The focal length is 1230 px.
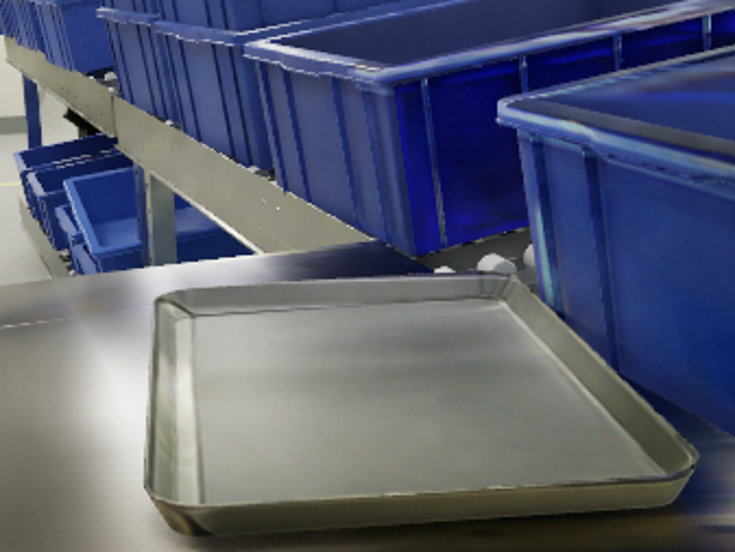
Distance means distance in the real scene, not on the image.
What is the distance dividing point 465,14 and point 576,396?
81.0 cm

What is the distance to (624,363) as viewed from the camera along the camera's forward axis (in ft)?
2.540

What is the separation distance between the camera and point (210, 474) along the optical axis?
0.607m

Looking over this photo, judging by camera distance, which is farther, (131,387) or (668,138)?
(131,387)

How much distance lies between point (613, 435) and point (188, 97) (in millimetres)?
1173

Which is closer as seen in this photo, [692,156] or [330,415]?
[692,156]

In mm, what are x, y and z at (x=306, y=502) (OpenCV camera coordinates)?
(-27, 100, 539)

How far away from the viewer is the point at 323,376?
0.744 metres

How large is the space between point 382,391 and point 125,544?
0.216m

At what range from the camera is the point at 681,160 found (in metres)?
0.641

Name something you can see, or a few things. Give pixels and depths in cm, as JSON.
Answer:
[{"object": "grey tray", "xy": [467, 411], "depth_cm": 68.6}]

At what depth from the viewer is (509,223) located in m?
1.113

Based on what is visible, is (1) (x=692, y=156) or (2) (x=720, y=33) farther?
(2) (x=720, y=33)

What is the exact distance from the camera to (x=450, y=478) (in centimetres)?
60.0

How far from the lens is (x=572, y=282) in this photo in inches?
31.88

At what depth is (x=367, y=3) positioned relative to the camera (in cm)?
150.6

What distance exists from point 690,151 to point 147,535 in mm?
329

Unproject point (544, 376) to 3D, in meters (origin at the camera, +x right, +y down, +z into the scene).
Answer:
(0.106, 0.060, 0.741)
